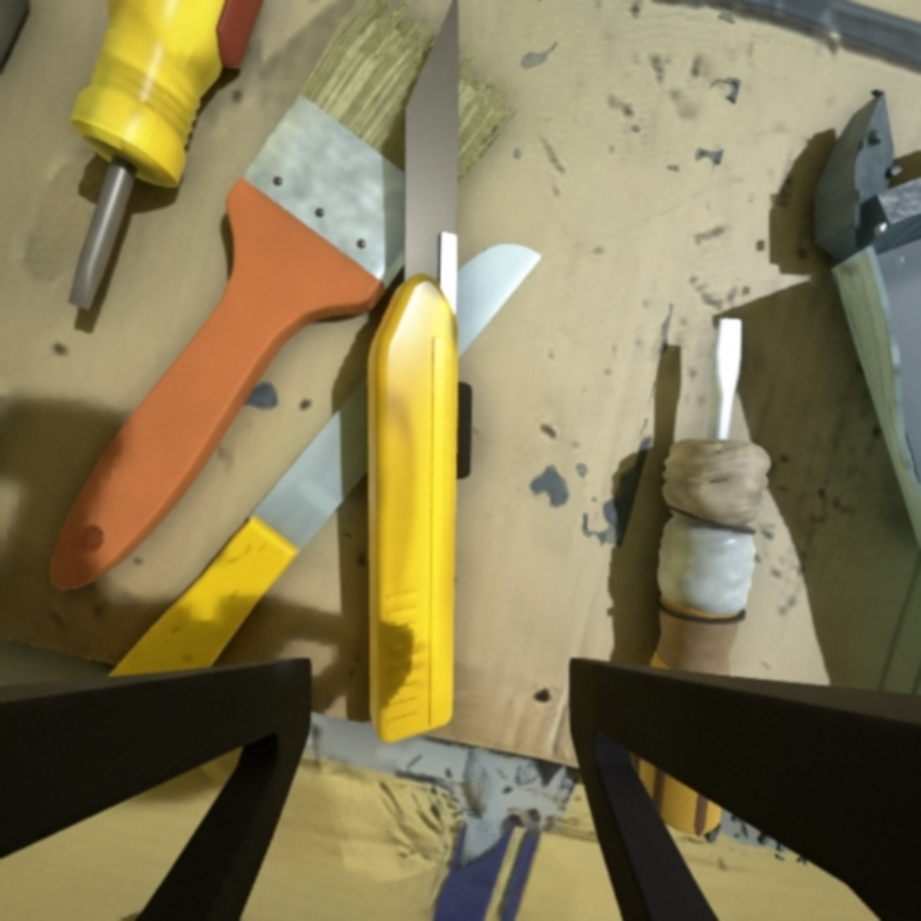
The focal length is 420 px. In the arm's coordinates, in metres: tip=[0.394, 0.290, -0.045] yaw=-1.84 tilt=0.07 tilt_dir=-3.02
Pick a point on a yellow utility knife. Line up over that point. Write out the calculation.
Yellow utility knife: pixel (423, 513)
Where the gripper would land: (443, 597)
Gap right in the picture: about -0.006 m
Gap up in the picture: about 0.028 m
Picture right, in the arm's axes = (cos(yaw), sin(yaw)) = (cos(-1.84), sin(-1.84)) = (-0.266, -0.964)
Picture up, in the arm's axes = (-sin(yaw), cos(yaw)) = (0.964, -0.266)
Move = gap right * picture right + gap up * picture up = -0.006 * (-0.266, -0.964) + 0.028 * (0.964, -0.266) = (0.029, -0.002) m
Goal = tip + move = (0.394, 0.290) + (0.029, -0.002) = (0.423, 0.288) m
Distance to move = sqrt(0.029^2 + (-0.002)^2) = 0.029 m
Lined up before moving (within 0.02 m)? 0.029 >= 0.02, so no
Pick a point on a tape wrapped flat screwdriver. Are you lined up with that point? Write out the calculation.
Tape wrapped flat screwdriver: pixel (733, 478)
Where the gripper would land: (443, 597)
Gap right in the picture: about 0.085 m
Gap up in the picture: about 0.038 m
Picture right, in the arm's axes = (cos(yaw), sin(yaw)) = (cos(-1.84), sin(-1.84)) = (-0.266, -0.964)
Picture up, in the arm's axes = (-sin(yaw), cos(yaw)) = (0.964, -0.266)
Move = gap right * picture right + gap up * picture up = 0.085 * (-0.266, -0.964) + 0.038 * (0.964, -0.266) = (0.014, -0.092) m
Goal = tip + move = (0.394, 0.290) + (0.014, -0.092) = (0.408, 0.198) m
Distance to move = sqrt(0.014^2 + (-0.092)^2) = 0.093 m
Lined up (within 0.02 m)? 0.093 >= 0.02, so no
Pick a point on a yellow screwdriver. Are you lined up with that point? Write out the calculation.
Yellow screwdriver: pixel (151, 42)
Where the gripper would land: (443, 597)
Gap right in the picture: about -0.081 m
Gap up in the picture: about 0.160 m
Picture right, in the arm's axes = (cos(yaw), sin(yaw)) = (cos(-1.84), sin(-1.84)) = (-0.266, -0.964)
Picture up, in the arm's axes = (-sin(yaw), cos(yaw)) = (0.964, -0.266)
Move = gap right * picture right + gap up * picture up = -0.081 * (-0.266, -0.964) + 0.160 * (0.964, -0.266) = (0.176, 0.036) m
Goal = tip + move = (0.394, 0.290) + (0.176, 0.036) = (0.570, 0.326) m
Distance to move = sqrt(0.176^2 + 0.036^2) = 0.180 m
Lined up (within 0.02 m)? 0.180 >= 0.02, so no
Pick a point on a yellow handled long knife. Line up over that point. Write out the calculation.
Yellow handled long knife: pixel (248, 554)
Where the gripper would land: (443, 597)
Gap right in the picture: about -0.063 m
Gap up in the picture: about 0.012 m
Picture right, in the arm's axes = (cos(yaw), sin(yaw)) = (cos(-1.84), sin(-1.84)) = (-0.266, -0.964)
Picture up, in the arm's axes = (-sin(yaw), cos(yaw)) = (0.964, -0.266)
Move = gap right * picture right + gap up * picture up = -0.063 * (-0.266, -0.964) + 0.012 * (0.964, -0.266) = (0.028, 0.058) m
Goal = tip + move = (0.394, 0.290) + (0.028, 0.058) = (0.422, 0.348) m
Distance to move = sqrt(0.028^2 + 0.058^2) = 0.064 m
Lined up before moving (within 0.02 m)? 0.064 >= 0.02, so no
